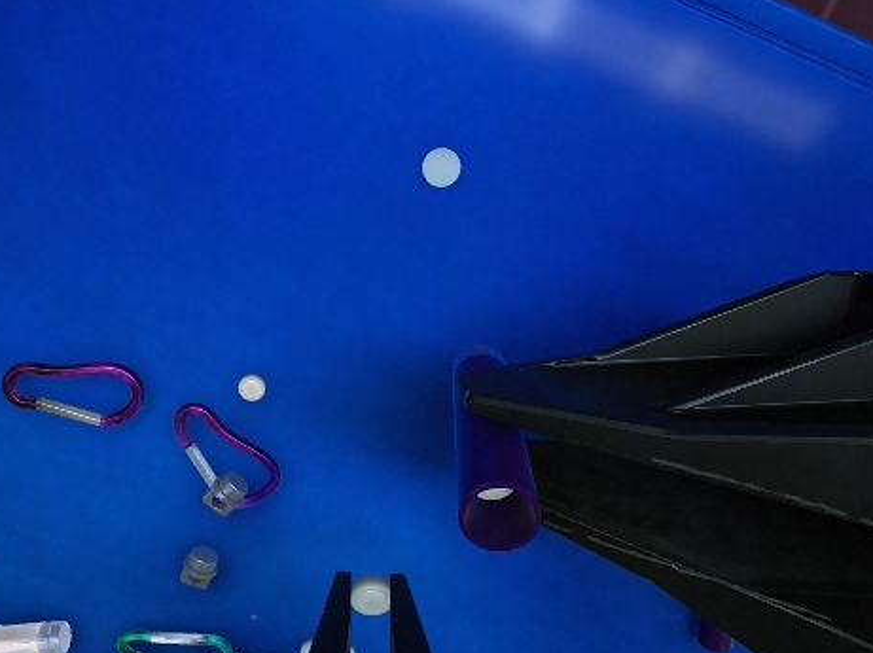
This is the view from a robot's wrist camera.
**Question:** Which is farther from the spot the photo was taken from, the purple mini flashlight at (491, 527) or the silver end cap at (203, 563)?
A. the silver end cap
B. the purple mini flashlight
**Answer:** A

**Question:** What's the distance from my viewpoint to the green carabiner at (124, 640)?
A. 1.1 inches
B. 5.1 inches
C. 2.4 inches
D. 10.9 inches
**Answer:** D

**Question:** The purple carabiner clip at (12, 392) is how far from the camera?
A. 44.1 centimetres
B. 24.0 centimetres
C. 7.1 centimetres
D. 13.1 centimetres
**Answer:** B

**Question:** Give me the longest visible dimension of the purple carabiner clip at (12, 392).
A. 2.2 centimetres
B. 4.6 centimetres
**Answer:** B

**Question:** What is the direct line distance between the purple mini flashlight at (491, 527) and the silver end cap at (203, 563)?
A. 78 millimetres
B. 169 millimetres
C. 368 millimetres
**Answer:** B

